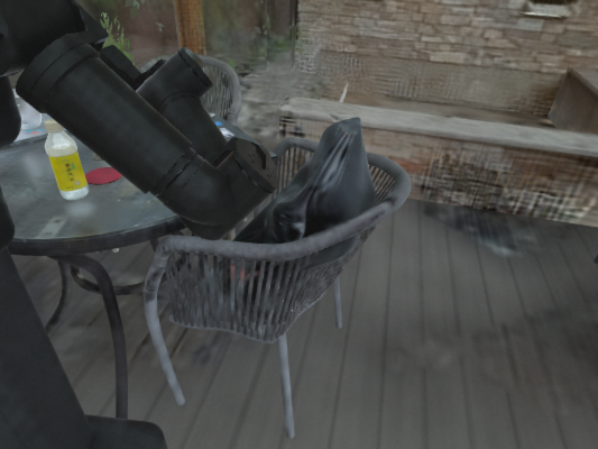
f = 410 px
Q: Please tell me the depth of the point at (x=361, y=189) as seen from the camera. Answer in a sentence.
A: Seen from the camera, the point at (x=361, y=189) lies at a depth of 898mm.
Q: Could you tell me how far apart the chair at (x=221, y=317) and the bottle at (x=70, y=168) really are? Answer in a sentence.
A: The chair at (x=221, y=317) and the bottle at (x=70, y=168) sit about 494mm from each other.
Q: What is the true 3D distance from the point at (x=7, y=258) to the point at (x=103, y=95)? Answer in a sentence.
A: Taking depth into account, the point at (x=7, y=258) and the point at (x=103, y=95) are 379mm apart.
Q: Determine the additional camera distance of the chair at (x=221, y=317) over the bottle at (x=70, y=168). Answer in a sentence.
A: In this image, the chair at (x=221, y=317) is behind the bottle at (x=70, y=168) by roughly 199mm.
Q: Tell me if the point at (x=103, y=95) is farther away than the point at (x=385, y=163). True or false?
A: false
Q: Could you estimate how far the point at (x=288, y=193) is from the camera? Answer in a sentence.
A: The point at (x=288, y=193) is at a depth of 937mm.
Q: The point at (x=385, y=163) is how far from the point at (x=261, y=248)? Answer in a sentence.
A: Measured point to point, the point at (x=261, y=248) and the point at (x=385, y=163) are 443mm apart.
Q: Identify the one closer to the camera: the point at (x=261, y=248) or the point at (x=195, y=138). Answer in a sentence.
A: In the comparison between the point at (x=261, y=248) and the point at (x=195, y=138), the closer to the camera is the point at (x=195, y=138).
